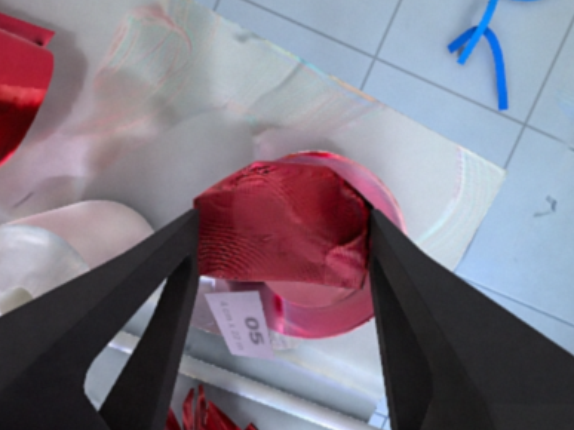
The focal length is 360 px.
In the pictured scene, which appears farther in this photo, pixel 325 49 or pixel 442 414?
pixel 325 49

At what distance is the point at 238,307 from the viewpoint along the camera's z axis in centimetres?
14.7

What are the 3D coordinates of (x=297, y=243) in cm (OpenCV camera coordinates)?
(0.4, 0.8, 11.5)

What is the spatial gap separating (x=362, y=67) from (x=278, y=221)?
0.828m

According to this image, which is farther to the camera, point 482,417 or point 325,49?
point 325,49

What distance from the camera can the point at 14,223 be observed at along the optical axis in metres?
0.144

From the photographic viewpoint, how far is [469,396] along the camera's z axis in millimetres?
51

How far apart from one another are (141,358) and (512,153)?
38.01 inches

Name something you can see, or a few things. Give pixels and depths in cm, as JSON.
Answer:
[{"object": "long white rod", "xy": [281, 404], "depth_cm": 19.8}, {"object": "blue ribbon", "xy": [475, 31], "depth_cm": 73.7}]

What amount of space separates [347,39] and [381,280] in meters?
0.849

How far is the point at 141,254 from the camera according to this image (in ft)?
0.292

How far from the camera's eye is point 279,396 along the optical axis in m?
0.200

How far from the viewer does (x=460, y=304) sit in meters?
0.065

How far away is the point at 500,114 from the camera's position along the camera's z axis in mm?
826

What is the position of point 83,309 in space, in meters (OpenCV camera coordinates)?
(-0.035, 0.015, 0.069)

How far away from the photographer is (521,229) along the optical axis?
0.876m

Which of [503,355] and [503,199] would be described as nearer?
[503,355]
